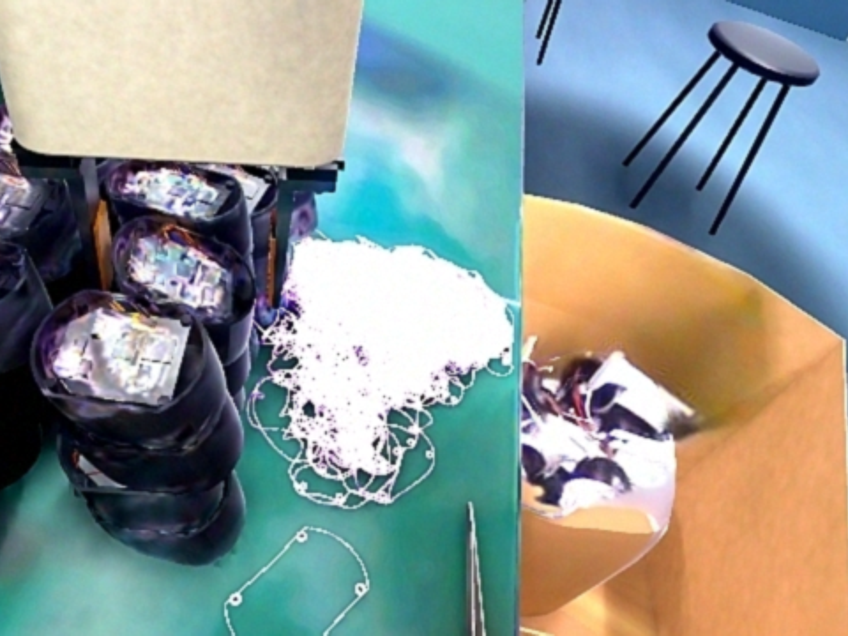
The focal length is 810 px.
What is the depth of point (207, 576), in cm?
45.4
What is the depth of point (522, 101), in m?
1.000
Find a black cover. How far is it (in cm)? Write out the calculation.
Pixel: (83, 366)
Edges: (30, 353), (225, 385)
Size in pixels = sqrt((225 - 30)**2 + (385 - 353)**2) = 198 px
Physical size ~ 9.3 cm
Distance = focal length * physical size / size in pixels = 810 * 9.3 / 198 = 38.0 cm
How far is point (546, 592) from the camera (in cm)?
138.0
